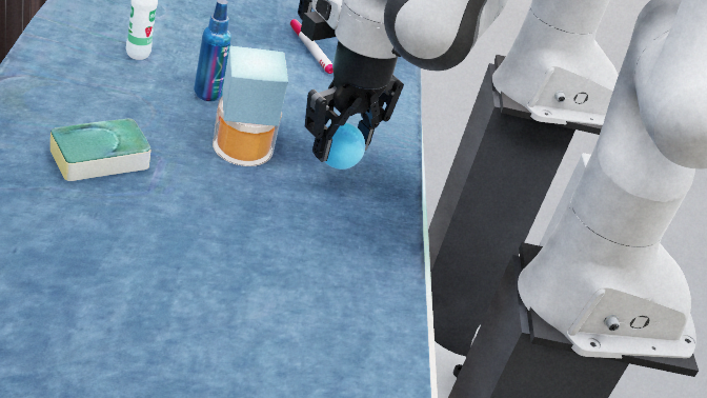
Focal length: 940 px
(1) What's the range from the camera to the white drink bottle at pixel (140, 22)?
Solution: 133 centimeters
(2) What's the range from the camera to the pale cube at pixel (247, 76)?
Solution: 116 centimeters
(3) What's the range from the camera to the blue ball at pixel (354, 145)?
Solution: 120 centimeters
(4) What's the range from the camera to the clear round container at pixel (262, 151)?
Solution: 123 centimeters
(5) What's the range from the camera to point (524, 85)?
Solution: 150 centimeters
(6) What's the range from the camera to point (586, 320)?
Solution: 110 centimeters
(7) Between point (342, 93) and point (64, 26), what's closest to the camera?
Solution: point (342, 93)
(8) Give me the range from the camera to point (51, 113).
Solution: 123 centimeters
